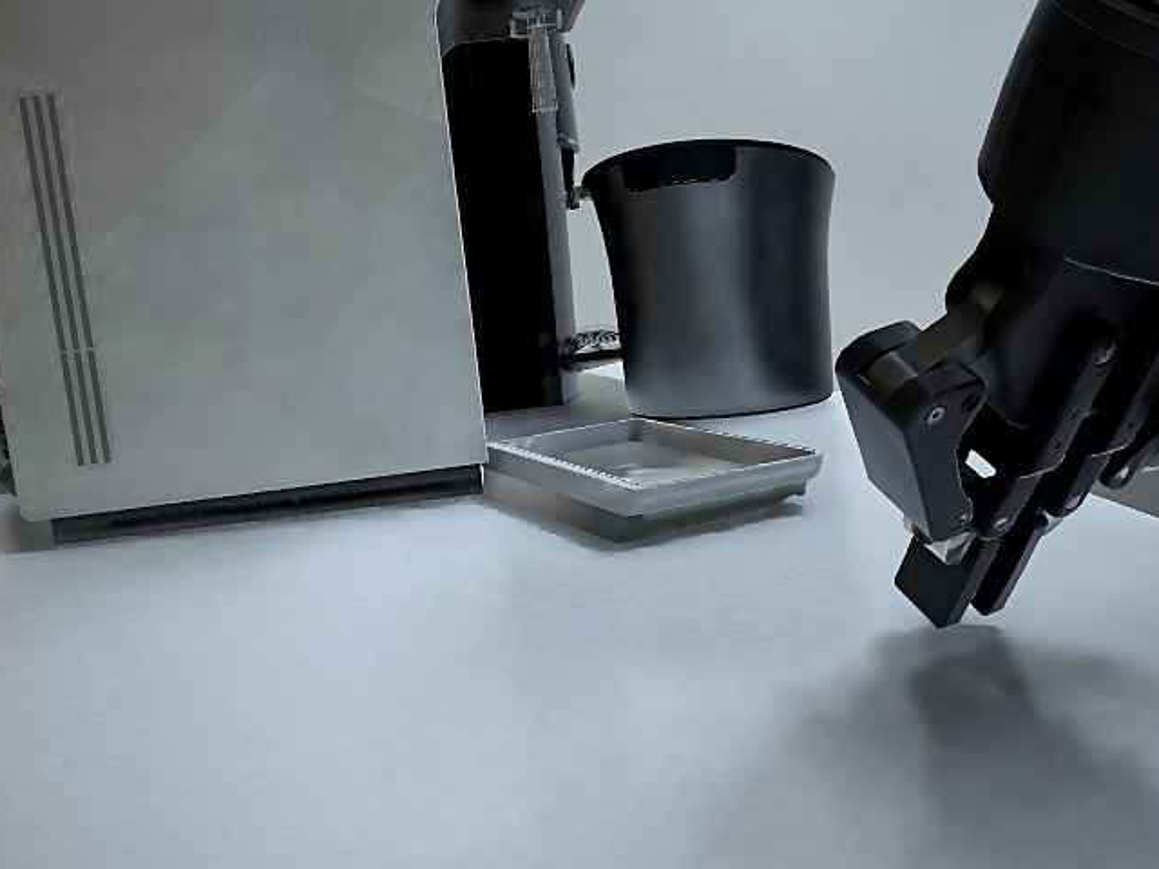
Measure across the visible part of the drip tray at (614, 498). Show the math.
Real size ≈ 15.6 cm
Edge pixels: (505, 501), (816, 449)
Size in pixels = √((816 - 505)² + (501 - 449)²) = 315 px
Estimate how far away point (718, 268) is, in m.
0.783
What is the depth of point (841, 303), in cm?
177.6
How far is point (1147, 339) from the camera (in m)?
0.288
